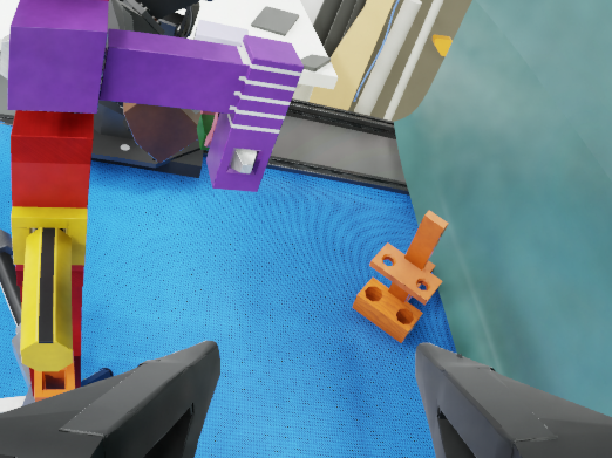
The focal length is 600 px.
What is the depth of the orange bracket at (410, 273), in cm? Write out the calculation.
Actual span ≈ 6.2 cm
Edge pixels: (378, 252), (436, 290)
Apparent span = √((436 - 378)² + (290 - 252)²) = 69 px
Depth = focal length · actual span / apparent span = 600 · 6.2 / 69 = 53.9 cm
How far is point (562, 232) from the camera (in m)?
0.522
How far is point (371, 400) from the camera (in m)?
0.535
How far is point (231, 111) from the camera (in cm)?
20.1
